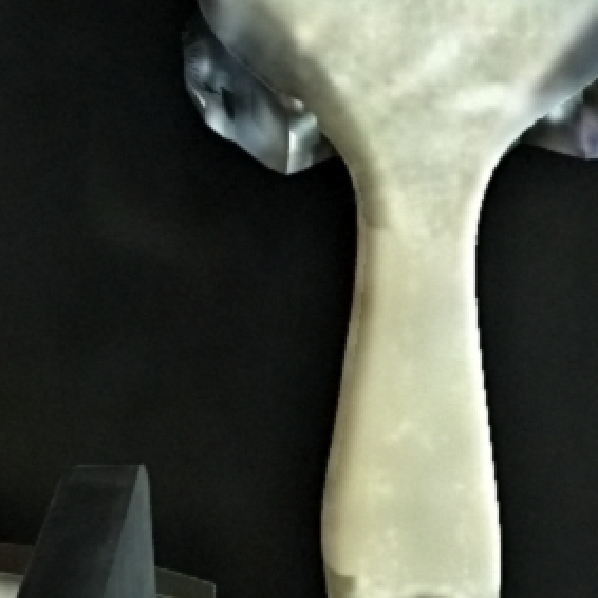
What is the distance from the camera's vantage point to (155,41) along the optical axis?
0.186 m

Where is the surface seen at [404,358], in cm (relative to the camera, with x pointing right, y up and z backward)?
(1.4, -0.8, -19.0)

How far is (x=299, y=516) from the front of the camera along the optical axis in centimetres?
21.2

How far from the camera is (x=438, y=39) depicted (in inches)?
6.75

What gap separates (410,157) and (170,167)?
3.4 cm

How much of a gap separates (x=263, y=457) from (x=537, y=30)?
0.073 metres

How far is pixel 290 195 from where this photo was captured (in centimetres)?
19.3

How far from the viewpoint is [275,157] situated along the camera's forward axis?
0.586ft

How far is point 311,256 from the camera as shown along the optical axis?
0.197 m

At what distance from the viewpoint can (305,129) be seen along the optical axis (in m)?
0.175

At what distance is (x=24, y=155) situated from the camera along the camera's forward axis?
19.2 centimetres

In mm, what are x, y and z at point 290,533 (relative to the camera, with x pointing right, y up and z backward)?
(-1, -33, -213)

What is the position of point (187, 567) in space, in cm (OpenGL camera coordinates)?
(-1.6, -3.8, -21.6)

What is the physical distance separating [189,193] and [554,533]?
72 mm

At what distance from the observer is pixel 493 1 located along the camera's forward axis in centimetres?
17.0
